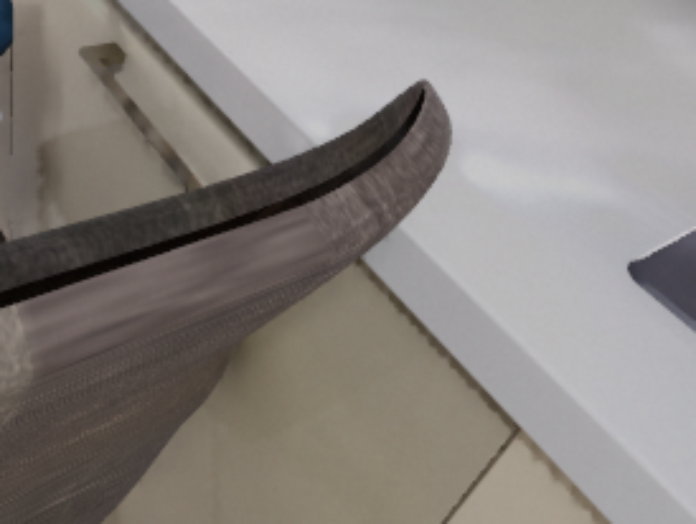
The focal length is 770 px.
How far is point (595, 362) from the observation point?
348mm

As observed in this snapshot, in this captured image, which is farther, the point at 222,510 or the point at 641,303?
the point at 222,510

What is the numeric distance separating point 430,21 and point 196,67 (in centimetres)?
17.2

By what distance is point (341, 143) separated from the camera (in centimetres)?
26.3

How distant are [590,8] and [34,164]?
21.75 inches

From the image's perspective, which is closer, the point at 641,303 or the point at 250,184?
the point at 250,184

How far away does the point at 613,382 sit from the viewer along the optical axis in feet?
1.12

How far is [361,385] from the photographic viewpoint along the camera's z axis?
0.46 m

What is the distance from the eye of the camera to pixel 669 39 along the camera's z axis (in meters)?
0.62

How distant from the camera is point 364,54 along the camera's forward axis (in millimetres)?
478

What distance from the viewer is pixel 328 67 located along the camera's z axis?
45.6 cm

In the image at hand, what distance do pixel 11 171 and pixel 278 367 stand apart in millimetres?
500

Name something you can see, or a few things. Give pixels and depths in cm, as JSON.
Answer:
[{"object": "chair", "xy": [3, 382], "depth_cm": 18.0}]

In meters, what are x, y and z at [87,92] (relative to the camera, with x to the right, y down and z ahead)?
(-0.222, -0.144, 0.629)

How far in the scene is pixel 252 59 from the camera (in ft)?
1.44

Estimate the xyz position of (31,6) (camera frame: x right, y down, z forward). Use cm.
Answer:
(-29.2, -23.6, 66.7)

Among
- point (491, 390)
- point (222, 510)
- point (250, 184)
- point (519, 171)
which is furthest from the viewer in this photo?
point (222, 510)

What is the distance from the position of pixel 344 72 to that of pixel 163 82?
14.7cm
